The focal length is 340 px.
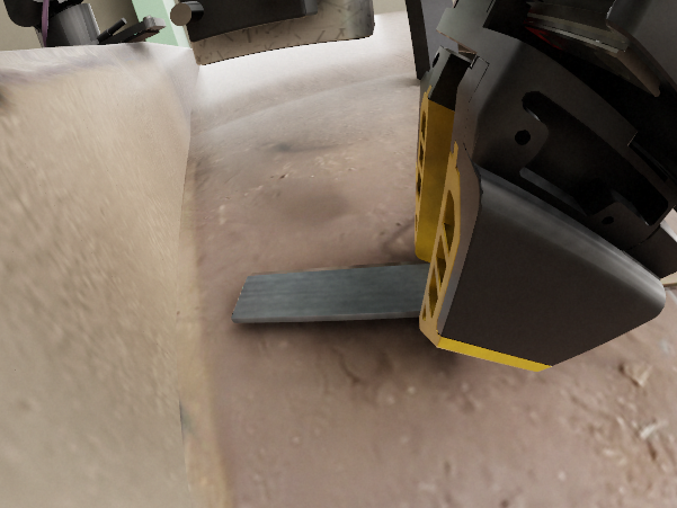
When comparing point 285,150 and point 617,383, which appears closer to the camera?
point 617,383

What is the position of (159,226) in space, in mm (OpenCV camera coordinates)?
(-96, -16, 165)

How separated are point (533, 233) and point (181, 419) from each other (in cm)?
11.7

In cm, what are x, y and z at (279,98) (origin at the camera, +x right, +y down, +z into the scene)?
(-8.2, -22.2, 44.6)

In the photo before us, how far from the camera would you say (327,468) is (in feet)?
0.267

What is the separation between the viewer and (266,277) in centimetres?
13.9

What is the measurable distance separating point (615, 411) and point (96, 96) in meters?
0.237

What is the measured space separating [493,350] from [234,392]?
0.084 meters

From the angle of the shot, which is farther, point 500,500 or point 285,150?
point 285,150

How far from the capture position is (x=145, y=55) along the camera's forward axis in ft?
0.958

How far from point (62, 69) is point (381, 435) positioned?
18.9cm

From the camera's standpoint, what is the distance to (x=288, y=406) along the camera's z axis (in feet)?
0.325

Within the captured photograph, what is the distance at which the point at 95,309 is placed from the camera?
0.257 feet

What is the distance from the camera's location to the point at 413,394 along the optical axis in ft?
0.310

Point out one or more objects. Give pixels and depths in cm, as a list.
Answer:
- grey metal strip (256,305): 12.7 cm

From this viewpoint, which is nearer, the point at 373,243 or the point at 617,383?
the point at 617,383

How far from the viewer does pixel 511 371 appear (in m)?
0.092

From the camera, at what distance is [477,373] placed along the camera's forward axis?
9.5cm
